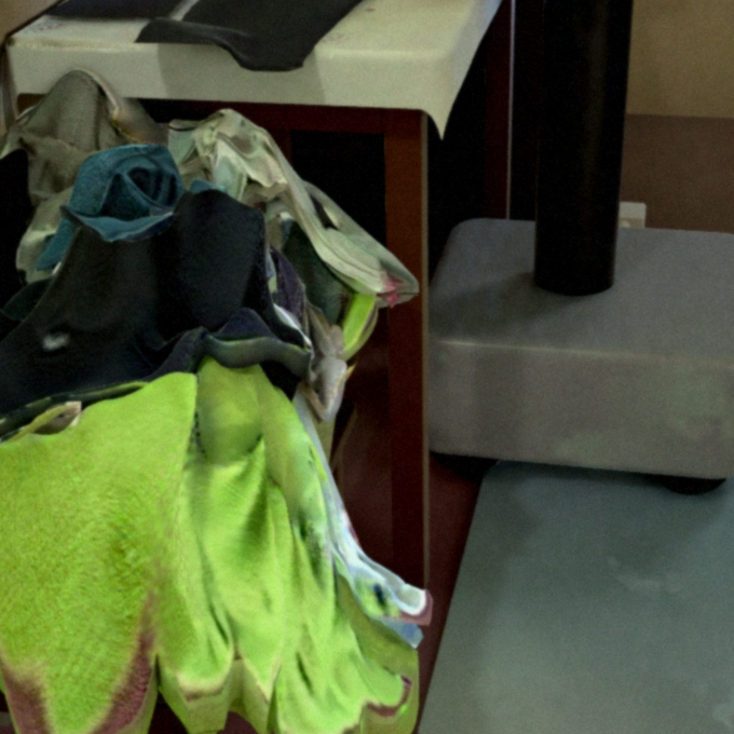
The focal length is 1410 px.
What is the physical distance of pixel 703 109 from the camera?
3.690 metres

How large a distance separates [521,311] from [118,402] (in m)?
1.108

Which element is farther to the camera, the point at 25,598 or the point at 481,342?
the point at 481,342

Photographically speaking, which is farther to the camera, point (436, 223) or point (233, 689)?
point (436, 223)

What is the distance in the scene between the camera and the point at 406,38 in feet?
5.294

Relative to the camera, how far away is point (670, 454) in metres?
2.101

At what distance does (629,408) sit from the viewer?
6.818ft

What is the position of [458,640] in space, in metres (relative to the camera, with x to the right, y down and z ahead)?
(0.121, 0.362, 1.867)

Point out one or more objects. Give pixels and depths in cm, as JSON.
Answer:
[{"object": "teal garment", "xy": [110, 178], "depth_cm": 143.2}, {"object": "lime garment", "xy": [102, 616], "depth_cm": 107.6}, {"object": "pale crumpled garment", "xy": [330, 231], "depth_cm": 160.3}, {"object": "lime green curved strip", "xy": [362, 326], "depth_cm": 149.0}]

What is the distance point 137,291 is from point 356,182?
1505mm

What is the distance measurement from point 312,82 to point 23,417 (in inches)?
24.18

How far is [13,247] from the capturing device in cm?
144.2

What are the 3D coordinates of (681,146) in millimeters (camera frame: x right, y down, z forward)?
(784, -550, 3510)

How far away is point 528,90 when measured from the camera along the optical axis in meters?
2.571

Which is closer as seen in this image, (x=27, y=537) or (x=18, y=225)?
(x=27, y=537)

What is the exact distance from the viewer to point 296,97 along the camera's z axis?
1616 millimetres

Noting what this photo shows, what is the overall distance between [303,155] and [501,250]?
21.67 inches

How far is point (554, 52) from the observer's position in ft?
6.701
